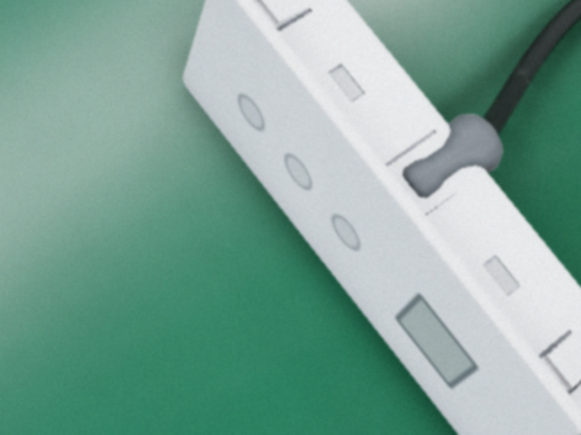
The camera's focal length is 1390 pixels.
Q1. From this vantage point, how far off is the black cable @ 501,117? (in meters) Number only.
A1. 0.351

Q2. How far off is point 298,370 from whoever took this picture? (in meters) Number only.
A2. 0.375

Q3. Q: distance between point 270,181 and the black cable @ 501,117? (in meters) Number only.
A3. 0.066

Q4. Is the camera more than 0.8 metres away from point 460,264?
A4. No

Q5. Looking at this photo, what's the depth of point 202,28? (in meters) Number only.
A5. 0.357

Q6. How far away does point 172,186 sit from the point where this was shot? (in meters) Number only.
A6. 0.385

